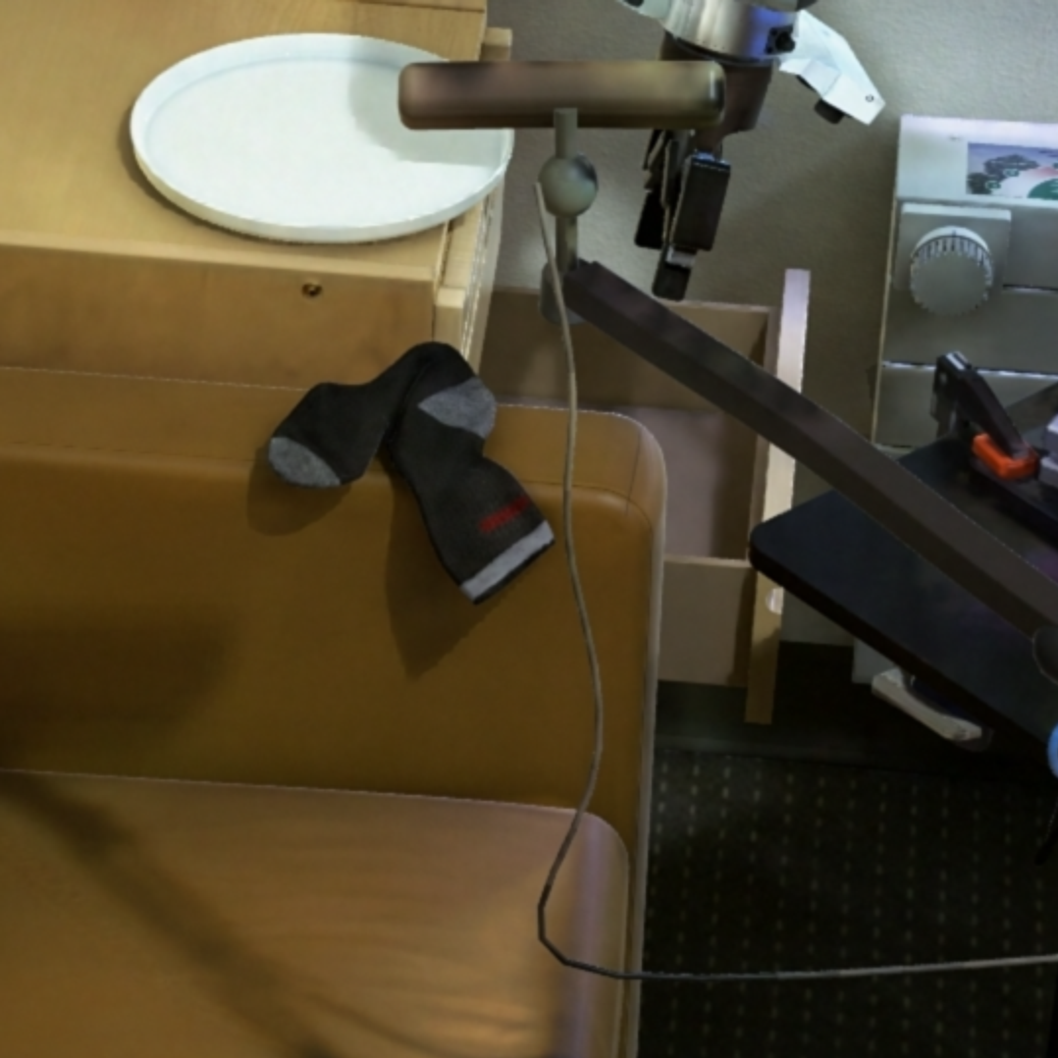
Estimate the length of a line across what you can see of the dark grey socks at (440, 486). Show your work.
Real size ≈ 17.2 cm
Opposite edges: (336, 382), (524, 570)
Apparent size = √((524 − 336)² + (570 − 382)²) = 266 px
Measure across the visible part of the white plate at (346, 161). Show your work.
Real size ≈ 26.3 cm
Opposite edges: (131, 138), (514, 138)
Apparent size = 514 − 131 = 383 px
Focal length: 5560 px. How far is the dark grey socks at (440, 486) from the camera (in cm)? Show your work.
Distance from the camera = focal length × real size ÷ apparent size = 5560 × 17.2 ÷ 266 = 359.5 cm
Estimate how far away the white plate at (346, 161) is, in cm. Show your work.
Distance from the camera = focal length × real size ÷ apparent size = 5560 × 26.3 ÷ 383 = 381.8 cm
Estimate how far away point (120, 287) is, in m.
3.725
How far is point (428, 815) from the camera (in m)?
3.658
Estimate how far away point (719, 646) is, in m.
3.866
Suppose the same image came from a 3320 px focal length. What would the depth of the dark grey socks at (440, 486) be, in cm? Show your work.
Distance from the camera = focal length × real size ÷ apparent size = 3320 × 17.2 ÷ 266 = 214.7 cm
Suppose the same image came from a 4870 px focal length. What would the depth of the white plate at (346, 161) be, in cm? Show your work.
Distance from the camera = focal length × real size ÷ apparent size = 4870 × 26.3 ÷ 383 = 334.4 cm
